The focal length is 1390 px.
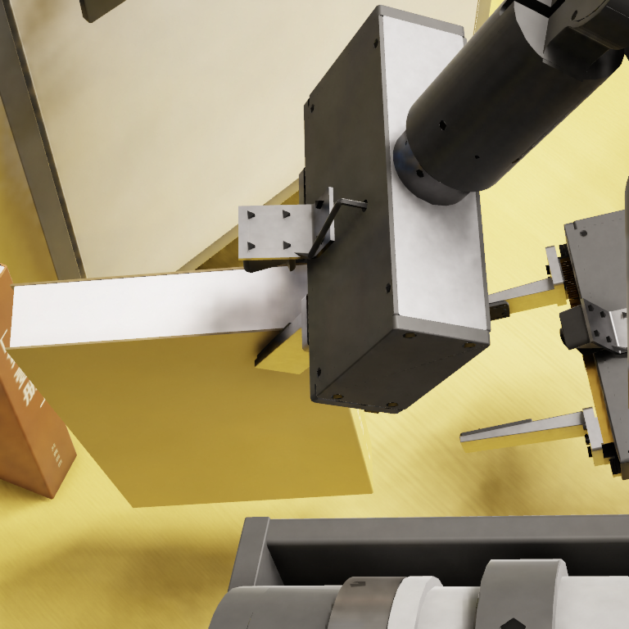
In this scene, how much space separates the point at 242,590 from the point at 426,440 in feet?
2.408

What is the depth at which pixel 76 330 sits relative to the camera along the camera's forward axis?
69.4 centimetres

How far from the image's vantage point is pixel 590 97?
121.9 cm

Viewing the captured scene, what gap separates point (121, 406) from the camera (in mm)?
766

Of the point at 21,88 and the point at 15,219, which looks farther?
the point at 15,219

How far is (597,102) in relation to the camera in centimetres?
121.6

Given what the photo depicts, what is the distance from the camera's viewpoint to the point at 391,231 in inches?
21.95

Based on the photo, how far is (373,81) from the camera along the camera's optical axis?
0.596 metres

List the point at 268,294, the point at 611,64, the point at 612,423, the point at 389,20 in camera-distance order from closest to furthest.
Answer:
the point at 611,64, the point at 389,20, the point at 268,294, the point at 612,423

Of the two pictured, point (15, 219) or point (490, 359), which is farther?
point (490, 359)

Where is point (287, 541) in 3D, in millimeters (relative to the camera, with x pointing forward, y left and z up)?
(346, 7, -57)

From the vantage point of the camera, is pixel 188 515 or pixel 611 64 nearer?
pixel 611 64

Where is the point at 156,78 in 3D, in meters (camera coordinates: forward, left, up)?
(0.798, 0.091, 0.136)

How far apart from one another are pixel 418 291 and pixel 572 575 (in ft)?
0.738

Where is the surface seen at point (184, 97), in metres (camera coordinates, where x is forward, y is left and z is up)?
(0.832, 0.078, 0.130)

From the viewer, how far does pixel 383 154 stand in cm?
57.5

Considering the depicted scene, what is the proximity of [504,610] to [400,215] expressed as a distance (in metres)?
0.289

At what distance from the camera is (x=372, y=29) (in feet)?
1.992

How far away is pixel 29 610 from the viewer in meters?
0.988

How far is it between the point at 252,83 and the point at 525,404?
351mm

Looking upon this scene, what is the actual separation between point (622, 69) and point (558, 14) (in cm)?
78.3

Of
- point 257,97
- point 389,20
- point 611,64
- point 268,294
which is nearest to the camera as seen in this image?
point 611,64
